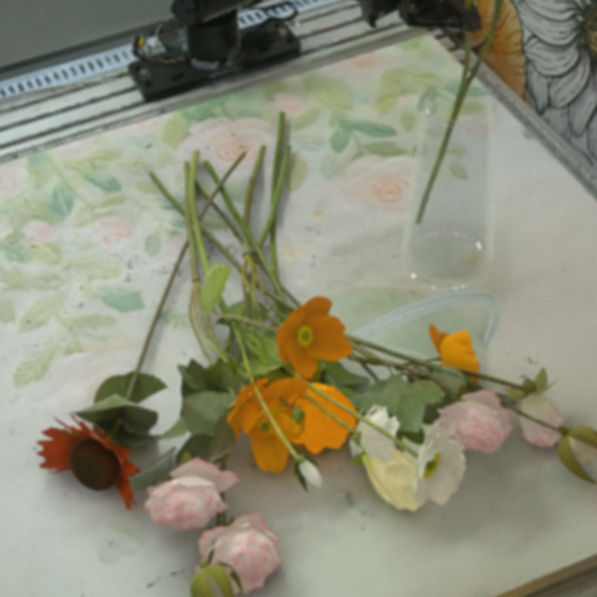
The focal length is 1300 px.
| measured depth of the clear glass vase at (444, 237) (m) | 1.209 |
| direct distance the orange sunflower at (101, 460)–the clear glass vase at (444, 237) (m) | 0.379 |
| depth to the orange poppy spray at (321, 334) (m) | 1.024 |
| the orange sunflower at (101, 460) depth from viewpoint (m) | 1.081 |
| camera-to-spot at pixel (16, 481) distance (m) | 1.112 |
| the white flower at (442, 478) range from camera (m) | 1.017 |
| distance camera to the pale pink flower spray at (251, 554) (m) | 1.003 |
